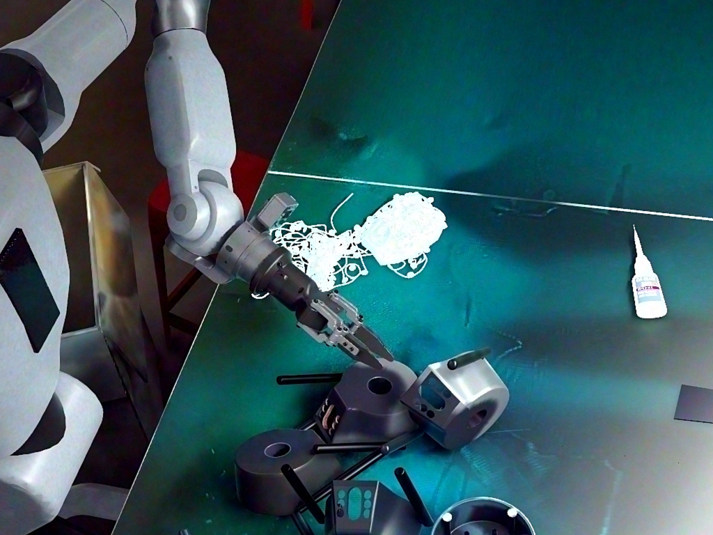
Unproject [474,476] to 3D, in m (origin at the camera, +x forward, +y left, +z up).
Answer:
(1.431, -0.152, -0.269)

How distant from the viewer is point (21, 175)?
1179 mm

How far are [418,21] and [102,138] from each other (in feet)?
4.316

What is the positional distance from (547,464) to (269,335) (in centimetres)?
44.7

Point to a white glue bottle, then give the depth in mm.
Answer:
[649, 283], 1588 mm

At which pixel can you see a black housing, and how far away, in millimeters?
[389,512], 1285 millimeters

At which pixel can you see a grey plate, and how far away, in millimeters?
(691, 401), 1473 millimeters

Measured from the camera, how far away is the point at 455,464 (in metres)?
1.446

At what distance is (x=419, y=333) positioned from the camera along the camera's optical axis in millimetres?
1597

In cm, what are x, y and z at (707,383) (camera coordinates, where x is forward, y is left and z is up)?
(149.3, -47.2, -15.6)

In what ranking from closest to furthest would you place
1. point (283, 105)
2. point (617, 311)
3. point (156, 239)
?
point (617, 311), point (156, 239), point (283, 105)

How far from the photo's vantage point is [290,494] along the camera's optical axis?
135.6 centimetres

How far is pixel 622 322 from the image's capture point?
157.5 centimetres

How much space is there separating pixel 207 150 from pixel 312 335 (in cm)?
27.6

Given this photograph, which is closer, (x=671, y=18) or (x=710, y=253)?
(x=710, y=253)

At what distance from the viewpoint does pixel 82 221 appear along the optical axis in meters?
2.251

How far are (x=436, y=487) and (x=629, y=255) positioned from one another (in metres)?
0.489

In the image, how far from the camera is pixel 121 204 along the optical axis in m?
2.927

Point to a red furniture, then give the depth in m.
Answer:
(159, 201), 2.266 m

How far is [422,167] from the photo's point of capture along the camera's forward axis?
183.0cm

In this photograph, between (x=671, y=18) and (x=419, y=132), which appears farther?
(x=671, y=18)
